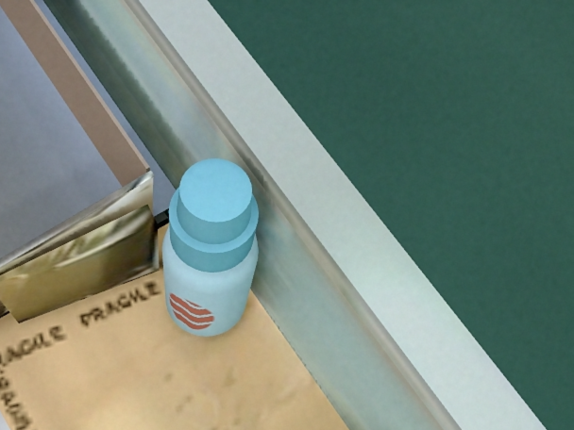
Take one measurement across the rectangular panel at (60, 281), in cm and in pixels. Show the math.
Real size ≈ 13.2 cm
Endpoints: (6, 308), (157, 235)
Apparent size = √((157 - 6)² + (308 - 235)²) = 168 px
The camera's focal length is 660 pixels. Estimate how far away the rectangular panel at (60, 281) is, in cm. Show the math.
Depth = focal length × real size / apparent size = 660 × 13.2 / 168 = 51.9 cm
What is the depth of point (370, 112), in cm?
73.2
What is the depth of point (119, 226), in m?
0.491
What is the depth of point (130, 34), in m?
0.515
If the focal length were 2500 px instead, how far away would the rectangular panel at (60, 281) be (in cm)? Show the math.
Depth = focal length × real size / apparent size = 2500 × 13.2 / 168 = 196.4 cm
